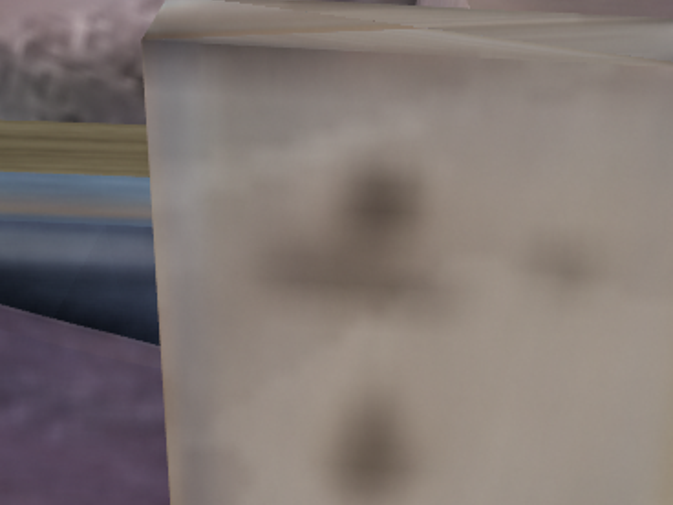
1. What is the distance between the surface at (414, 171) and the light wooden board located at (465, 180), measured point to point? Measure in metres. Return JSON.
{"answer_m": 0.003}
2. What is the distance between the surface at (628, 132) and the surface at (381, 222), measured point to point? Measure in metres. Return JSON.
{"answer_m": 0.013}
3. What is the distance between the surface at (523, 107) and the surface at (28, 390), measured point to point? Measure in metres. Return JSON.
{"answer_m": 0.079}
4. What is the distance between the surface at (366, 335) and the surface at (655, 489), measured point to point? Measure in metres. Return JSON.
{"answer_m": 0.018}
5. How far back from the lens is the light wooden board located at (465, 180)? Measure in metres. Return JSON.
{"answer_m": 0.066}
